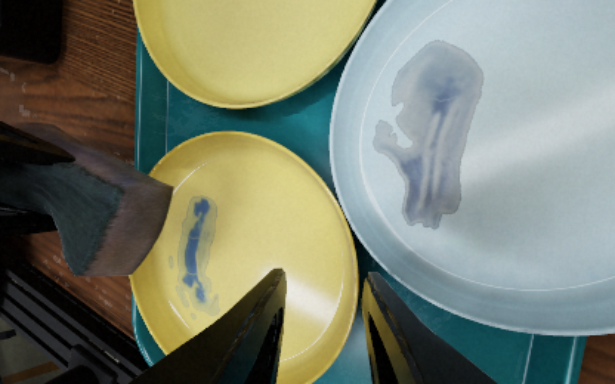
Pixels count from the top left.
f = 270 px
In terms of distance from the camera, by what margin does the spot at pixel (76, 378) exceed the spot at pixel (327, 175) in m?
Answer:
0.063 meters
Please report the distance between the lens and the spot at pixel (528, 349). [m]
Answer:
0.134 meters
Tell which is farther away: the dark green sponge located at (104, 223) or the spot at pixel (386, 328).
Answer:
the dark green sponge located at (104, 223)
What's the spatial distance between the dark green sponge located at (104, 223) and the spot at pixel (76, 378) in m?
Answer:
0.216 meters
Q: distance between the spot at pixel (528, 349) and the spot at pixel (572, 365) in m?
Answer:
0.020 meters
